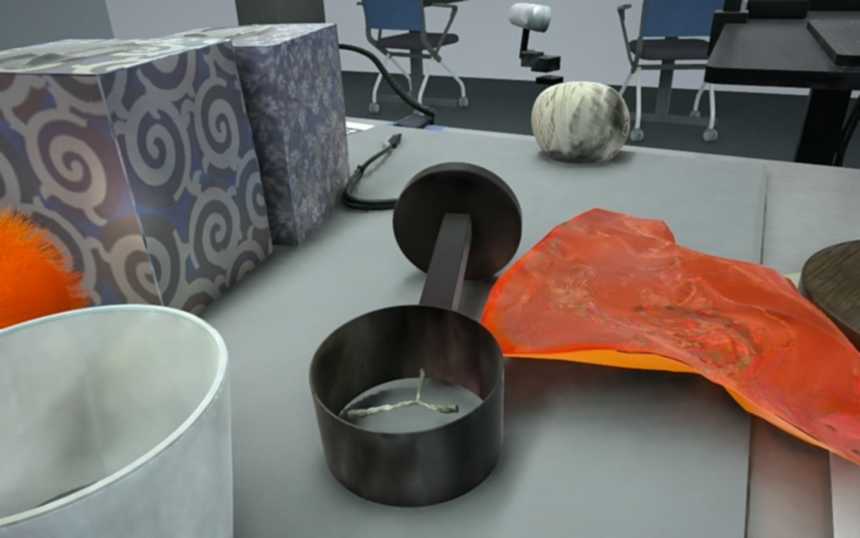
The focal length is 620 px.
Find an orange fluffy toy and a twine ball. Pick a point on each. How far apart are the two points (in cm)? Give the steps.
Orange fluffy toy: pixel (27, 280), depth: about 22.2 cm
Twine ball: pixel (592, 132), depth: about 53.6 cm
Offset in the image plane: about 31.0 cm
Depth offset = 53.6 - 22.2 = 31.4 cm
Total distance = sqrt(offset in the image plane^2 + depth offset^2) = sqrt(31.0^2 + 31.4^2) = 44.1 cm
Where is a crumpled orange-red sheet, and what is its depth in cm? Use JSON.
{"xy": [741, 346], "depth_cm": 24.1}
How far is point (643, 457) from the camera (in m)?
0.231
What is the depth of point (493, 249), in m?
0.349
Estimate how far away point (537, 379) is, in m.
0.276
